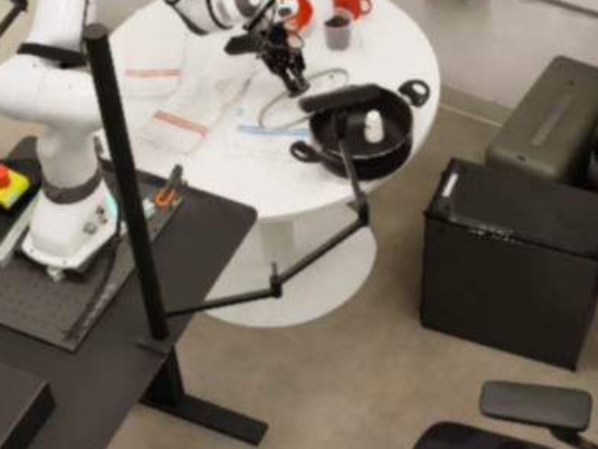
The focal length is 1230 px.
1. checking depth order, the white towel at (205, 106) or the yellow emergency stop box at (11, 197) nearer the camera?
the yellow emergency stop box
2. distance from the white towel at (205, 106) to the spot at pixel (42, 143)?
0.70 m
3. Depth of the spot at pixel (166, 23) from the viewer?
3.28 m
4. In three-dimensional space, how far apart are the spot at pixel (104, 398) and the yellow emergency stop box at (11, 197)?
0.55 m
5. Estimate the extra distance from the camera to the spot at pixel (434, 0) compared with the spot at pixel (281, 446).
0.55 m
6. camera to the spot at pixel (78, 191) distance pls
2.47 m
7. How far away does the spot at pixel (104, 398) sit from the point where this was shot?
2.35 m
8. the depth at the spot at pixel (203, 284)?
2.52 m
